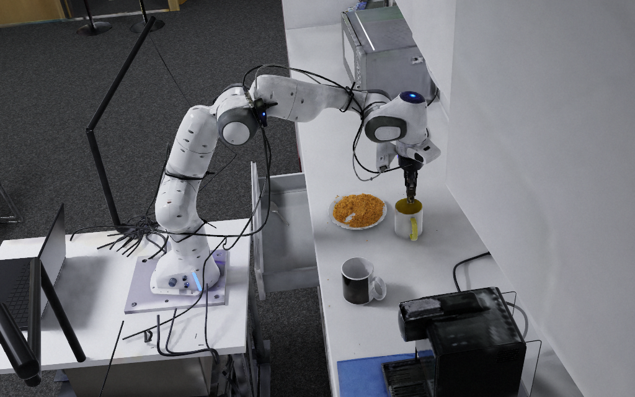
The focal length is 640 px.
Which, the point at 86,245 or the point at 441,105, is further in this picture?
the point at 441,105

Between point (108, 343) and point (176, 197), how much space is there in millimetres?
496

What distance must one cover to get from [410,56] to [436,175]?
0.525m

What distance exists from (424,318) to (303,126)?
128.3 cm

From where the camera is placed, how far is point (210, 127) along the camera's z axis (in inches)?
66.70

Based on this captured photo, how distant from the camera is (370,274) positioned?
1.688m

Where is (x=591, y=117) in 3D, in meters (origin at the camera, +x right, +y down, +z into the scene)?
(0.266, -0.079, 0.619)

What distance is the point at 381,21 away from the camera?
2.620 m

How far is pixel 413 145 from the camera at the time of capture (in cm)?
176.9

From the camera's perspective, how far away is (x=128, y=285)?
81.73 inches

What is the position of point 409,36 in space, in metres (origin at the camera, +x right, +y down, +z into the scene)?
(0.359, -0.629, 2.481)

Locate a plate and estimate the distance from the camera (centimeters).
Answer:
(352, 217), 202.4 centimeters

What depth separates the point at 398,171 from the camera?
7.266ft

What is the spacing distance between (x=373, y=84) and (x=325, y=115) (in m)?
0.230

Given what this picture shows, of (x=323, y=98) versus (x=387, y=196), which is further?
(x=387, y=196)

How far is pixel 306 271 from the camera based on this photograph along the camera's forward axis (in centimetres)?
205.4

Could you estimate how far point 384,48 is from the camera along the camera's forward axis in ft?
7.919
